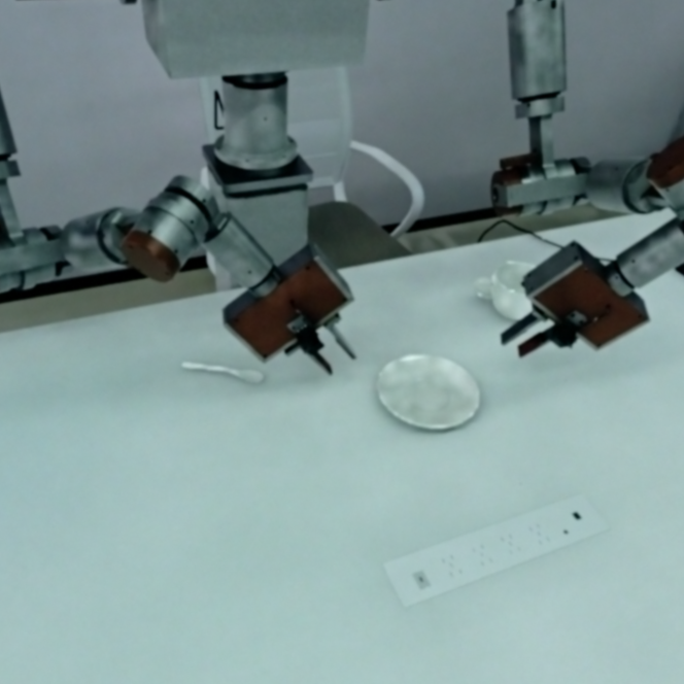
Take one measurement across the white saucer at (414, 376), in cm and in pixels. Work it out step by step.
Actual size ≈ 14.9 cm
Opposite edges: (378, 378), (478, 404)
Size in the image = √((478 - 378)² + (404 - 378)²) = 103 px
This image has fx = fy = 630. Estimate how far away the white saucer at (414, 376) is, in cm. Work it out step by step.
Depth = focal length × actual size / size in the image = 630 × 14.9 / 103 = 91.1 cm
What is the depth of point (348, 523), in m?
0.768
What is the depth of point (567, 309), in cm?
83.3
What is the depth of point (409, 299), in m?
1.106
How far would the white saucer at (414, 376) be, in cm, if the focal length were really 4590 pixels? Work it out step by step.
Depth = focal length × actual size / size in the image = 4590 × 14.9 / 103 = 664.0 cm
